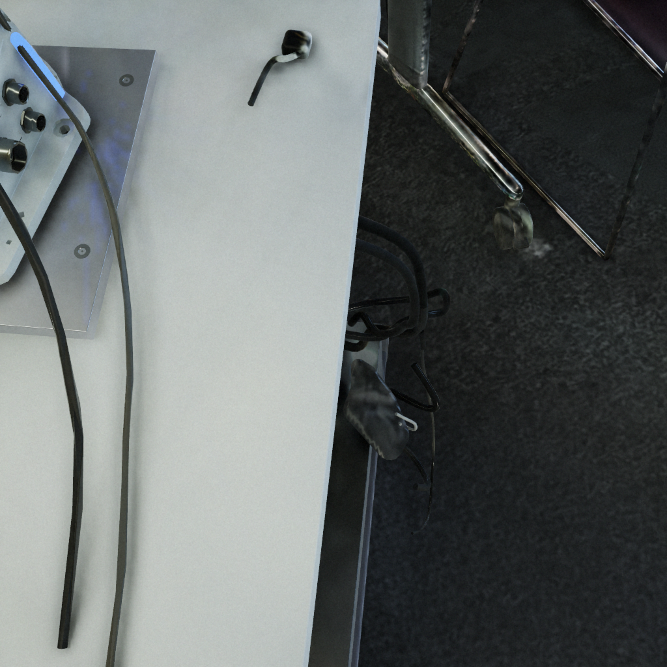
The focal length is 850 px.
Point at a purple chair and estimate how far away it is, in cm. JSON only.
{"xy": [626, 19], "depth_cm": 110.9}
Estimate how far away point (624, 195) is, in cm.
126.2
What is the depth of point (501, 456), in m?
1.312
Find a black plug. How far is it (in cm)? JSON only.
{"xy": [292, 41], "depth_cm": 67.5}
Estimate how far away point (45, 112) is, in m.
0.630
